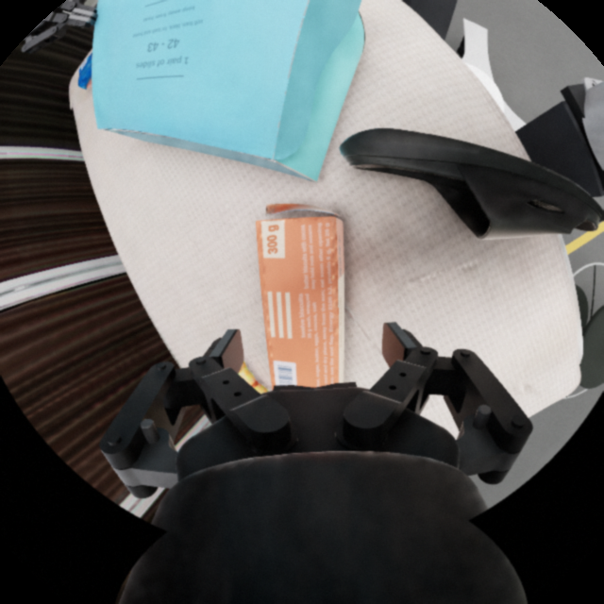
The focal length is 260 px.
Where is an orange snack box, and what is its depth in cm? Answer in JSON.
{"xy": [310, 314], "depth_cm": 27.3}
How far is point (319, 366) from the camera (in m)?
0.287
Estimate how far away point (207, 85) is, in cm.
15.4
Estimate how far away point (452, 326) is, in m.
0.280
